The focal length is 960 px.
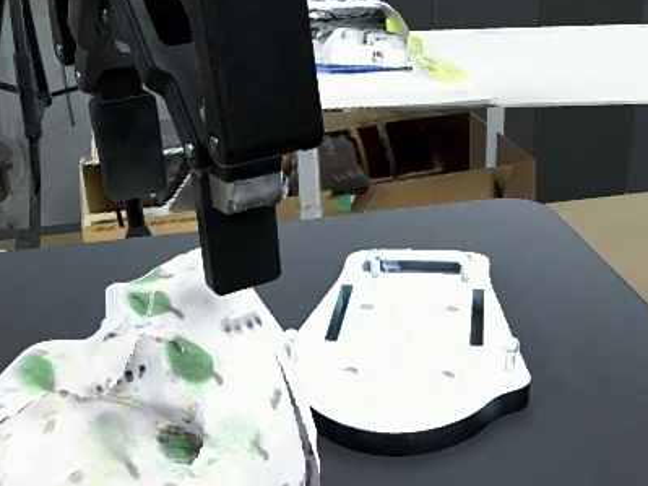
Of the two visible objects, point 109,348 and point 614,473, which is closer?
point 109,348

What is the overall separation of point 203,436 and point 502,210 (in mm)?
740

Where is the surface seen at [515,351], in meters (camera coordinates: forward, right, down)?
(0.678, 0.136, 0.078)

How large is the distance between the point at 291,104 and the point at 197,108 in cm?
3.1

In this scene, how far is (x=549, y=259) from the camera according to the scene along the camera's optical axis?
0.898 meters

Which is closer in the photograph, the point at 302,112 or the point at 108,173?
the point at 302,112

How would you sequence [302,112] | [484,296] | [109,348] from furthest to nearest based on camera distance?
[484,296] → [109,348] → [302,112]

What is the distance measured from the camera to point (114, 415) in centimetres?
31.8

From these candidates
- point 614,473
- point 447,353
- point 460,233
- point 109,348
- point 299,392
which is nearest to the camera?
point 109,348

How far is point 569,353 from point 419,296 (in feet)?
0.433

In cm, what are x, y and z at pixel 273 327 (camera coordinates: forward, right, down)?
(33.4, -1.7, 2.9)

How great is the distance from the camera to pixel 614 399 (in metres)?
0.685

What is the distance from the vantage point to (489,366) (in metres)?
0.696

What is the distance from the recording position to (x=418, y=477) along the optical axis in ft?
2.030

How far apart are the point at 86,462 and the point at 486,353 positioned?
1.463 ft

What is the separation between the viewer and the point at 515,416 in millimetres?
672

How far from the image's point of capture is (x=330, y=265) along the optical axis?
0.909 m

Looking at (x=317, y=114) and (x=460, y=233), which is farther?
(x=460, y=233)

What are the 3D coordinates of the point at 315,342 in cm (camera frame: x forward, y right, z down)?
(74.2, -0.6, 7.6)

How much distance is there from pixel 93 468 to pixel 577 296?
0.593m

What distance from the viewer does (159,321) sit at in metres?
0.310

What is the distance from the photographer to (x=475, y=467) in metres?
0.624

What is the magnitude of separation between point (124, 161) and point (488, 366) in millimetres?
416
